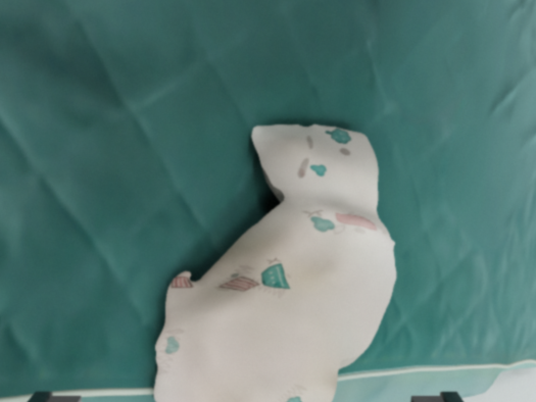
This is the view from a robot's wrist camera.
**State the lateral offset of the spot at [513, 162] with respect to the gripper tips.
a: left 7 in
b: right 7 in**
b

**Along the gripper's forward direction, how far do the fingertips have left to the printed baby garment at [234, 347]?
a: 2 in
b: 4 in**
b

**does the spot at [191, 111] fall within 15 in of gripper tips
a: Yes
b: No**
a

**if the hand moves 30 in straight ahead, does it still fall short of the spot at [513, 162]
a: No
b: Yes**
a

**Please say whether the printed baby garment lies to the right of the robot's hand.
a: Yes
b: No**
b

